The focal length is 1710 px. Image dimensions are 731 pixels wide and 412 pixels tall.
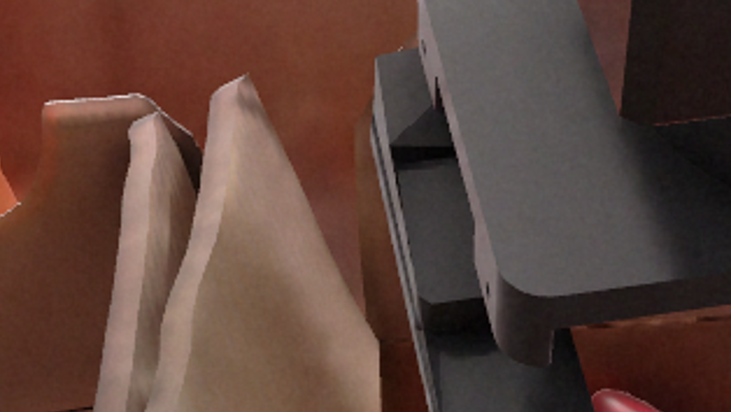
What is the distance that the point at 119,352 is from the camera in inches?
8.62

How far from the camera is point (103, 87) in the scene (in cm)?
41.5

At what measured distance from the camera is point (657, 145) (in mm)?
207

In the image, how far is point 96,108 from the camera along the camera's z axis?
0.298 m

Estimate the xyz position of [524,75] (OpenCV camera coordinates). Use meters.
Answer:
(0.020, -0.017, 0.217)

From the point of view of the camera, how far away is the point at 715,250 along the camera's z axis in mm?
195

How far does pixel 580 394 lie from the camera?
217 millimetres

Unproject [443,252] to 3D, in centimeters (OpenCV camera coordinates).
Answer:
(1.0, 0.6, 22.6)

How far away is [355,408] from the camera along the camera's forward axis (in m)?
0.285

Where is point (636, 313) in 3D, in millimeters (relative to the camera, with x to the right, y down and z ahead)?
(31, 12, 195)

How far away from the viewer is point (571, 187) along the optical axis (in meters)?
0.203

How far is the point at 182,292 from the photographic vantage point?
23.3 cm
